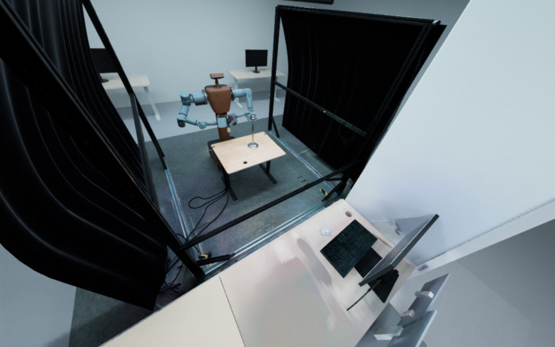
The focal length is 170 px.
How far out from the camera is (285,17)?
2.429 metres

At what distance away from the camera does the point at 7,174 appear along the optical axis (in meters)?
0.582

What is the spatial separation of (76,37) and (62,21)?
397 mm

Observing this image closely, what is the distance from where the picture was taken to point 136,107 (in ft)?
5.942

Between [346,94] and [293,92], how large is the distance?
0.791 m

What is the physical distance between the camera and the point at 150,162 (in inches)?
104.50

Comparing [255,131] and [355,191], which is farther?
[255,131]

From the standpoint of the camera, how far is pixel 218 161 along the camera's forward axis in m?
2.488

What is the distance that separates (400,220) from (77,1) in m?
3.071

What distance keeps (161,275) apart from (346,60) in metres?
3.040

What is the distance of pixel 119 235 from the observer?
120.8 centimetres

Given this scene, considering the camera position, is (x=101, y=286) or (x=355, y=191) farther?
(x=355, y=191)

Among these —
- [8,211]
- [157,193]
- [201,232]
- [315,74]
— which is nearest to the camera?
[8,211]

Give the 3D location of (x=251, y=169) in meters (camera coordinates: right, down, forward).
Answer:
(-0.439, -0.068, 2.771)

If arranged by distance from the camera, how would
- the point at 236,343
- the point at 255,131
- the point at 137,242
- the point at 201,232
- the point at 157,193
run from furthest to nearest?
the point at 255,131, the point at 157,193, the point at 201,232, the point at 137,242, the point at 236,343

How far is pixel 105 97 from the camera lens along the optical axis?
1946mm

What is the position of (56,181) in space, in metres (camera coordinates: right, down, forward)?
(-1.141, 0.043, 0.858)

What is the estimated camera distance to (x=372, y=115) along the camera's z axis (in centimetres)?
214.3

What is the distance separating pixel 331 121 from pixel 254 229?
200.5 cm

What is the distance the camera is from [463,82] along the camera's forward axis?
2.373 feet

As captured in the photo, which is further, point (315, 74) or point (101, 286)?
point (315, 74)

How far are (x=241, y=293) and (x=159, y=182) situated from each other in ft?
7.030

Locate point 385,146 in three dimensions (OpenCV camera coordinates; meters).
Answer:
(0.704, -0.178, 1.081)
